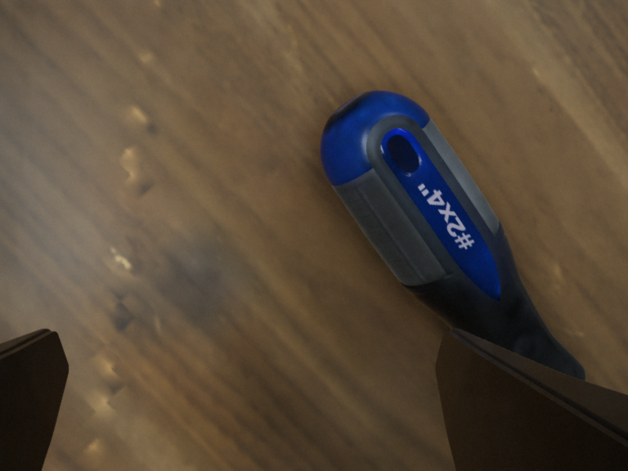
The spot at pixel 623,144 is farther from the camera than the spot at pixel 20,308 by 36 mm.
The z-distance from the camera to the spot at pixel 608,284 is 247 mm.
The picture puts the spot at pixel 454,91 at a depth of 232 mm.
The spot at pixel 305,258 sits 225 mm from the camera.
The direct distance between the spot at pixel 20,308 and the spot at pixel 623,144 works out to 200 mm.
